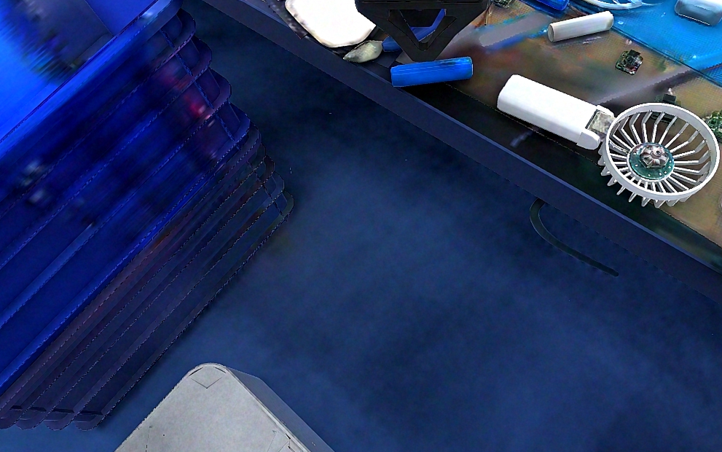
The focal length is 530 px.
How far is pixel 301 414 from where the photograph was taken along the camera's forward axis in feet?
3.37

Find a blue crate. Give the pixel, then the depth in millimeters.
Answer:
(221, 228), 962 millimeters

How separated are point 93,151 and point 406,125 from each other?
738 millimetres

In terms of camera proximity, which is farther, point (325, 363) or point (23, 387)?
point (325, 363)

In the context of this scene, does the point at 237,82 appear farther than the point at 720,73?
Yes

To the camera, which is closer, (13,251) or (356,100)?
(13,251)

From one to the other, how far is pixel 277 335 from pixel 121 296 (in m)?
0.33

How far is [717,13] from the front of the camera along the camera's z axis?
1.153ft

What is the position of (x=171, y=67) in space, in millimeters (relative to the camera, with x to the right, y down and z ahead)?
(-238, -199, 673)

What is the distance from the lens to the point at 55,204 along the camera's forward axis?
64.8cm

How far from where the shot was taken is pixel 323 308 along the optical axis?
109.8cm

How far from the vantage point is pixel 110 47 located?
580 millimetres

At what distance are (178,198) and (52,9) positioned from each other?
41.6 centimetres

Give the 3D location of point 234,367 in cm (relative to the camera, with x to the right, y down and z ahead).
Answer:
(-25.3, 28.4, 107.5)

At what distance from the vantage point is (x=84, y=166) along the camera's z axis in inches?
25.80

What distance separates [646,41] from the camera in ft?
1.19

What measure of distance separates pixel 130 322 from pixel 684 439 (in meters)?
0.99

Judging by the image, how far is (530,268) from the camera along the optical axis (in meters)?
1.08

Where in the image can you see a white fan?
(650, 159)
